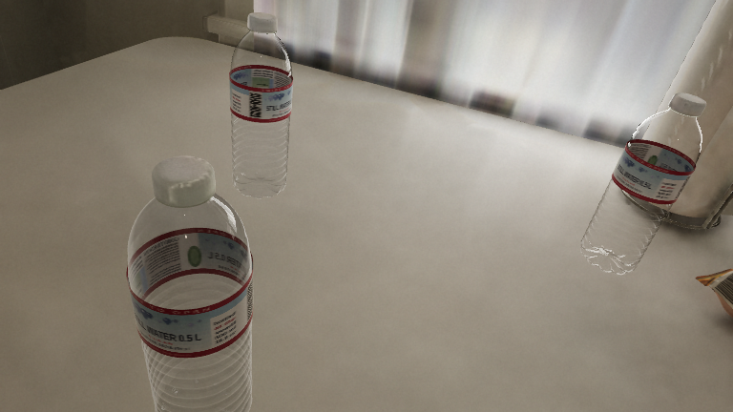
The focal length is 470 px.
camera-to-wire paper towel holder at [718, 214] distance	60.8cm
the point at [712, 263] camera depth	56.9cm
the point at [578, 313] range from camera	46.6cm
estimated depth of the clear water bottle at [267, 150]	50.5cm
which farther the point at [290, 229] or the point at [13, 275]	The point at [290, 229]
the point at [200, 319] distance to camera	23.8cm
